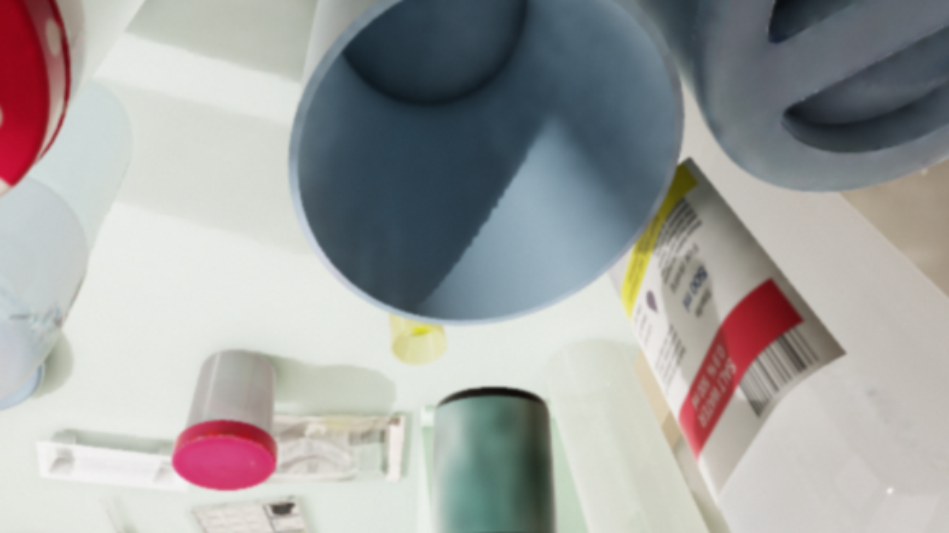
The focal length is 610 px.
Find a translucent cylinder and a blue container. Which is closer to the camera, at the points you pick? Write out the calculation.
Translucent cylinder: at (598, 405), depth ≈ 31.8 cm
Blue container: at (467, 158), depth ≈ 21.5 cm
Compare the depths: 21.5 < 31.8
Closer: blue container
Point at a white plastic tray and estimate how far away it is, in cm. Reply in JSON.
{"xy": [69, 458], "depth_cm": 36.9}
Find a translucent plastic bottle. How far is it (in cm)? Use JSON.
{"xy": [770, 378], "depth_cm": 15.2}
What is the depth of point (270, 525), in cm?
44.6
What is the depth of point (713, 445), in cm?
17.9
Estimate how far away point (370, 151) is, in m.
0.202
